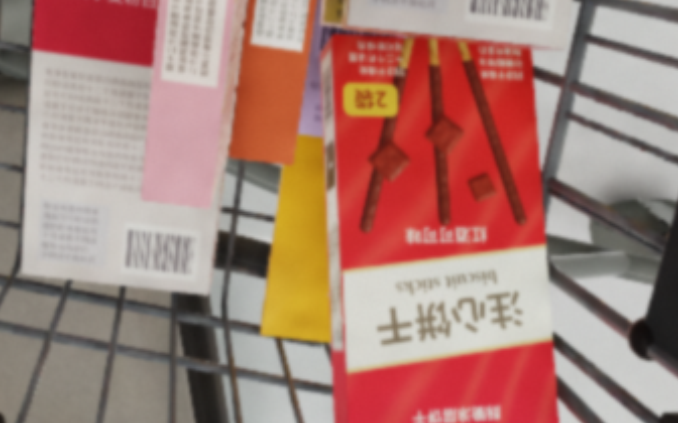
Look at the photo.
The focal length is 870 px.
(1) Which is farther out, the spot at pixel column 350, row 353 or the spot at pixel column 188, row 329? Use a full sentence.
Solution: Of the two, the spot at pixel column 350, row 353 and the spot at pixel column 188, row 329, the farther is the spot at pixel column 188, row 329.
(2) Give me the direct distance from the red snack box at pixel column 420, row 146 to the spot at pixel column 350, row 353. Use centimetres. Use a full sentence.
Solution: The distance of the red snack box at pixel column 420, row 146 from the spot at pixel column 350, row 353 is about 8.0 cm.
(3) How much distance separates the camera from the red snack box at pixel column 420, row 146 in centimetres? Use a full sentence.
Solution: The camera is separated from the red snack box at pixel column 420, row 146 by 32.2 cm.
